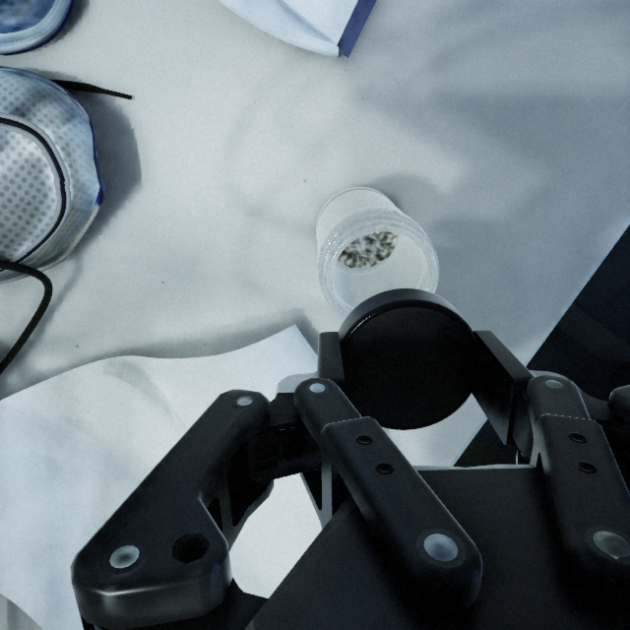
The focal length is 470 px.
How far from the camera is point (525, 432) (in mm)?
127

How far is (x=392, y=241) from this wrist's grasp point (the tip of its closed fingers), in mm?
100

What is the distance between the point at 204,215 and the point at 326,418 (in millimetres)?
190

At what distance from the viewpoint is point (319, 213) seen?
0.266 meters

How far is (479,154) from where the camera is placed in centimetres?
25.5

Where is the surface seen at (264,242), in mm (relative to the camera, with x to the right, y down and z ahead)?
(-29, -42, 272)

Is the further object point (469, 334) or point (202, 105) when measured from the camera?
point (202, 105)

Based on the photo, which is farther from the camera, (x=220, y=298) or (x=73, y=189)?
(x=220, y=298)

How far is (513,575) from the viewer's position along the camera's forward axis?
0.235 feet

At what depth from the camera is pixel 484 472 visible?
0.094m

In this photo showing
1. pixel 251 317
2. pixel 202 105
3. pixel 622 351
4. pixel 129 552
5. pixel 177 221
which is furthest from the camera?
pixel 622 351

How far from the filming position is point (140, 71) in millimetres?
240

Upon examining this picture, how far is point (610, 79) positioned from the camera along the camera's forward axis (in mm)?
242

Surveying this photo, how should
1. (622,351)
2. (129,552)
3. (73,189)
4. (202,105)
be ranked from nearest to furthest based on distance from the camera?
(129,552)
(73,189)
(202,105)
(622,351)

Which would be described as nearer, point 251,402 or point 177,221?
point 251,402

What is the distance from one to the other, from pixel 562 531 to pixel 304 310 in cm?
22.2

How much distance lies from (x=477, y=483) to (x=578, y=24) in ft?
0.814

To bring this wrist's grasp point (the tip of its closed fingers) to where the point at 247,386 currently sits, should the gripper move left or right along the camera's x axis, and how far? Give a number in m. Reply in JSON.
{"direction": "left", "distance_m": 0.068}

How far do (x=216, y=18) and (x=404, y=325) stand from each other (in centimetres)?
18.6

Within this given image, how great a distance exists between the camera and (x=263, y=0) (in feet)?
0.692

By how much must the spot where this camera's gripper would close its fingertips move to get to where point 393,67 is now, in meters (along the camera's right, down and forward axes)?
(0.008, -0.141, 0.070)

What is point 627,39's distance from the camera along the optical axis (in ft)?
0.773

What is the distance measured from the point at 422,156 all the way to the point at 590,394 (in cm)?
130.0

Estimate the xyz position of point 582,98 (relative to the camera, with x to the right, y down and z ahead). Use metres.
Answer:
(0.140, -0.113, 0.245)

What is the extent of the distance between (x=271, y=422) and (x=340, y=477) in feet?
0.082

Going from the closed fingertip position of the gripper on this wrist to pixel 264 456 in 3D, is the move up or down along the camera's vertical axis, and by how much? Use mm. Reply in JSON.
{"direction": "down", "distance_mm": 21}

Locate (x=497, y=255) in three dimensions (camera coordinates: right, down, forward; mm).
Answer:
(107, -35, 276)
